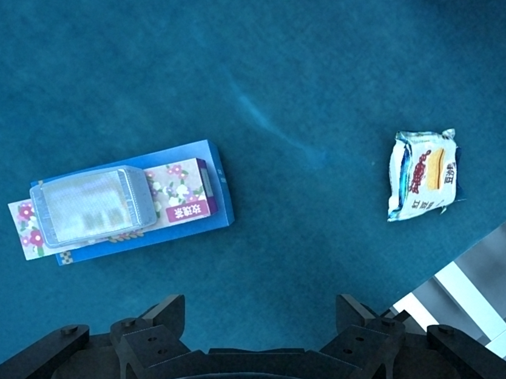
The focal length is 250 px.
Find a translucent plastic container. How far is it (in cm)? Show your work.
Pixel: (104, 199)
Endpoints: (84, 172), (101, 237)
Size in the image = √((101 - 84)² + (237 - 172)²) = 67 px
Real size ≈ 5.6 cm
Distance from the camera = focal length × real size / size in the image = 250 × 5.6 / 67 = 20.9 cm
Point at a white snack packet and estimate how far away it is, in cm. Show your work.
Pixel: (431, 162)
Endpoints: (424, 131), (427, 211)
Size in the image = √((427 - 424)² + (211 - 131)²) = 80 px
Real size ≈ 9.3 cm
Distance from the camera = focal length × real size / size in the image = 250 × 9.3 / 80 = 29.1 cm
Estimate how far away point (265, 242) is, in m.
0.34
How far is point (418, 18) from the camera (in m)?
0.31
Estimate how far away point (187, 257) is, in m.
0.34
